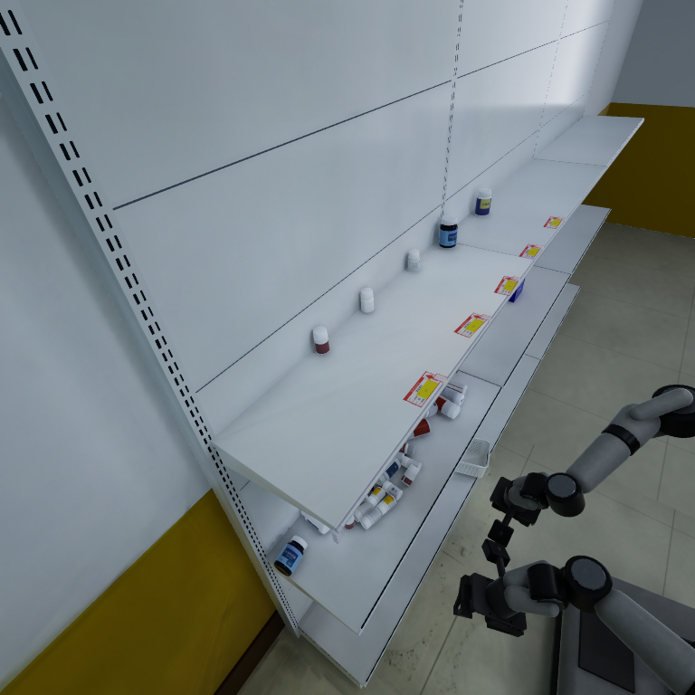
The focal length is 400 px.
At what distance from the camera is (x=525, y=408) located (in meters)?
2.218

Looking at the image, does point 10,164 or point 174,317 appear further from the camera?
point 174,317

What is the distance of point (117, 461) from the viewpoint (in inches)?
25.72

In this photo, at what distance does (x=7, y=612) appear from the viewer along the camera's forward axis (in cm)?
59.1

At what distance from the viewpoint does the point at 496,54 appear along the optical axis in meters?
1.116

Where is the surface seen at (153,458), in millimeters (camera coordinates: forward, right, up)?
(712, -344, -196)

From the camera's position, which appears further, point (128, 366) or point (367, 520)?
point (367, 520)

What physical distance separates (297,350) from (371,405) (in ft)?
0.664

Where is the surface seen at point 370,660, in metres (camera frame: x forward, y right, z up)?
(1.330, 0.076, -1.033)

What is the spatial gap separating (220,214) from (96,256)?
17.0 cm

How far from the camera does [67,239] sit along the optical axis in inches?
18.99

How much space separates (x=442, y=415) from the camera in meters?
1.354

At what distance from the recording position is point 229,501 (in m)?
0.832

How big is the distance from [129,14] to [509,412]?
2.068 meters

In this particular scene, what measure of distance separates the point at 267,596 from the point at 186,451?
0.819 metres

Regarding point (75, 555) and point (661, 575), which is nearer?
point (75, 555)

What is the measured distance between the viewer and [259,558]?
1022 mm
